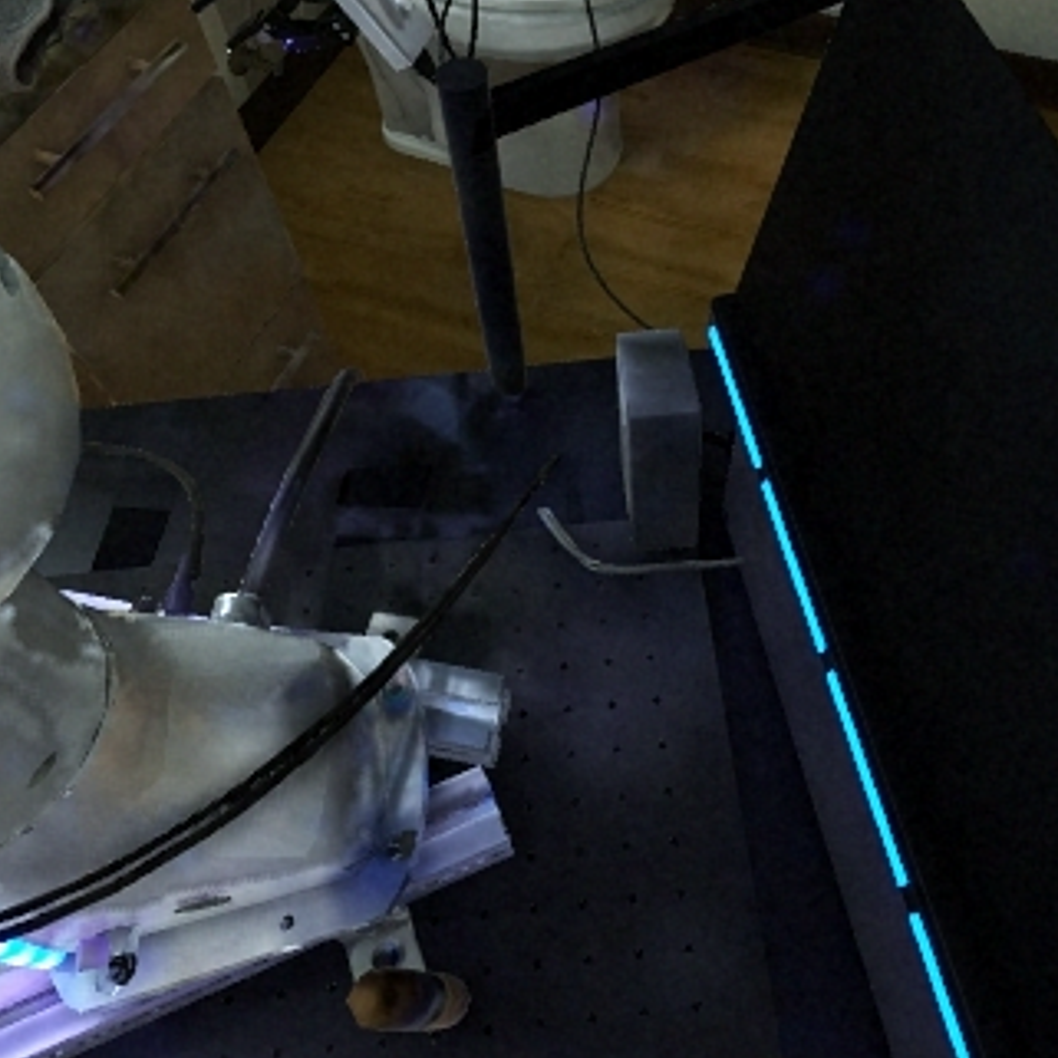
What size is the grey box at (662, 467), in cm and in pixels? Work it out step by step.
Physical size: about 13.2 cm
Edges: (656, 329), (666, 549)
Size in the image = sqrt((666 - 656)^2 + (549 - 329)^2) = 220 px
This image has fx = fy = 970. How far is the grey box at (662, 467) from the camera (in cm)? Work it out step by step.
Distance = focal length * physical size / size in the image = 970 * 13.2 / 220 = 58.2 cm
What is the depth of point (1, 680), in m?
0.302
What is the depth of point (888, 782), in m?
0.392
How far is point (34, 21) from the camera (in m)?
0.653
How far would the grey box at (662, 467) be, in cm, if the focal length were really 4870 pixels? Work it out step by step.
Distance = focal length * physical size / size in the image = 4870 * 13.2 / 220 = 292.2 cm
